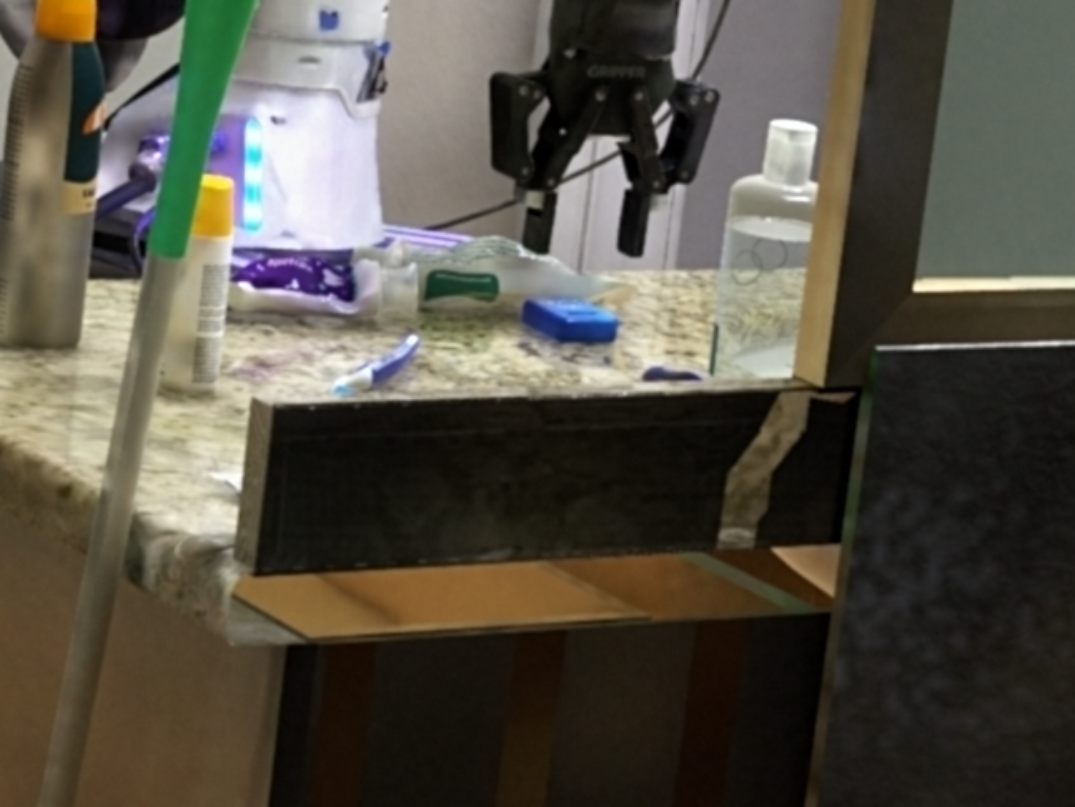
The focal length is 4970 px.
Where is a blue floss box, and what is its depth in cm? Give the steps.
Position in the image: (546, 318)
Edges: (521, 321), (618, 321)
Size in pixels = 618 - 521 = 97 px
Actual size ~ 5.9 cm
Depth = focal length * actual size / size in pixels = 4970 * 5.9 / 97 = 302.3 cm
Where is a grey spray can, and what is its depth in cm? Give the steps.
Position in the image: (39, 113)
Edges: (32, 349), (63, 40)
Size in pixels = sqrt((63 - 32)**2 + (349 - 40)**2) = 311 px
Actual size ~ 16.9 cm
Depth = focal length * actual size / size in pixels = 4970 * 16.9 / 311 = 270.1 cm
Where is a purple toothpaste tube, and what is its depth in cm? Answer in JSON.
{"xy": [308, 293], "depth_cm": 283.2}
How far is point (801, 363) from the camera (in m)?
2.468
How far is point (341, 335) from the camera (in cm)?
281.4
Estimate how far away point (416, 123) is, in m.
4.378
